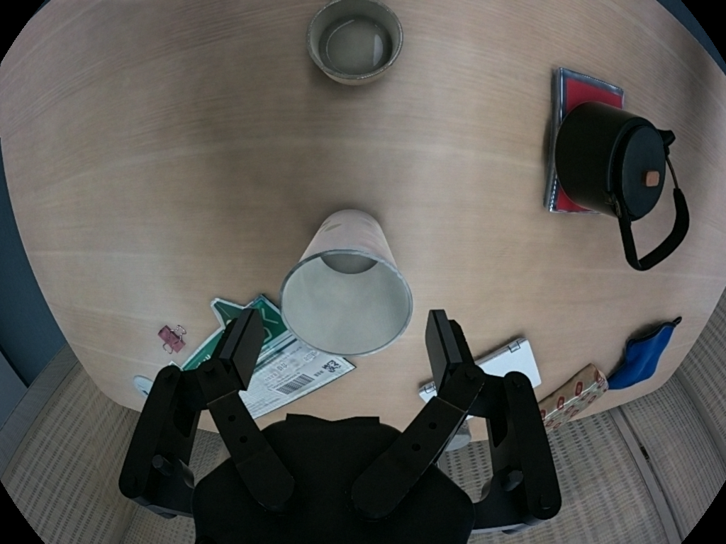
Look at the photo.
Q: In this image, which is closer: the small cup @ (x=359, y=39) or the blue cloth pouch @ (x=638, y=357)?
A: The small cup
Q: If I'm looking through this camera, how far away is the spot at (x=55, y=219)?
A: About 8.3 inches
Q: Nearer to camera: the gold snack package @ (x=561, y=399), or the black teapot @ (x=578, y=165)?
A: The black teapot
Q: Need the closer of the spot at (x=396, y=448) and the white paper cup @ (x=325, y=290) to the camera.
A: The spot at (x=396, y=448)
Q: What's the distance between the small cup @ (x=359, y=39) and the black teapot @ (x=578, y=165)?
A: About 6.9 inches
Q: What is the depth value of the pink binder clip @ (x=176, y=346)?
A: About 11.5 inches
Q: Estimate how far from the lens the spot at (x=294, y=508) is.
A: About 2.2 inches
